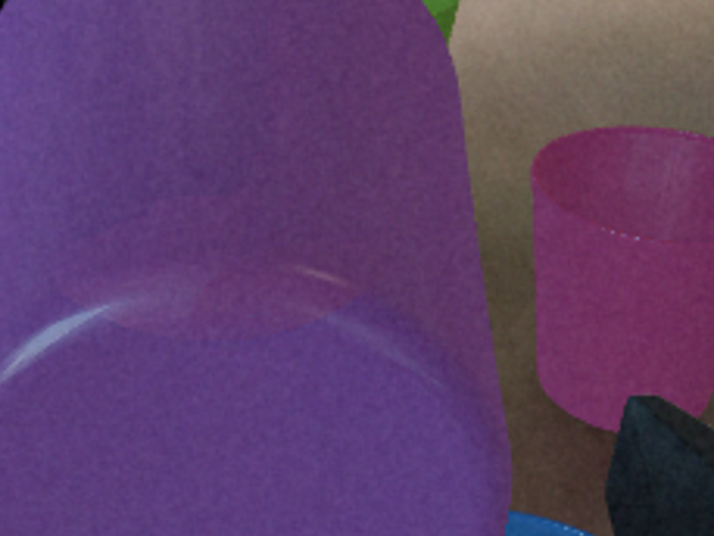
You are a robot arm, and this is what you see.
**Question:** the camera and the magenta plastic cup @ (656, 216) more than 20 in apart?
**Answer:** no

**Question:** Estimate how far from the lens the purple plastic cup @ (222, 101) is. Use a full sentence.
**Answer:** From where the picture was taken, the purple plastic cup @ (222, 101) is about 4.4 in away.

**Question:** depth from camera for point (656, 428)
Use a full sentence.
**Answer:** The estimated depth of point (656, 428) from the camera is 4.4 in.

